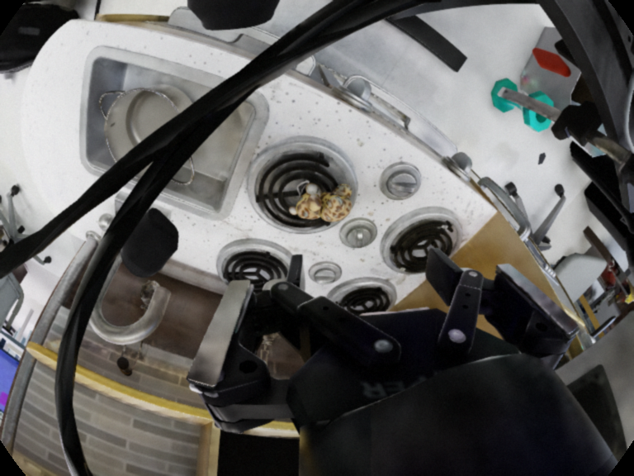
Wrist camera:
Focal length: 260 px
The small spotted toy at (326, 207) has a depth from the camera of 259 millimeters.
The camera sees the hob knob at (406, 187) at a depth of 287 millimeters.
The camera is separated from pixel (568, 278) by 645 millimeters.
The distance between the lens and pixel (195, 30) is 263 millimeters.
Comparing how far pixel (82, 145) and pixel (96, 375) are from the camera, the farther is pixel (82, 145).
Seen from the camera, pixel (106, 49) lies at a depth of 164 millimeters.
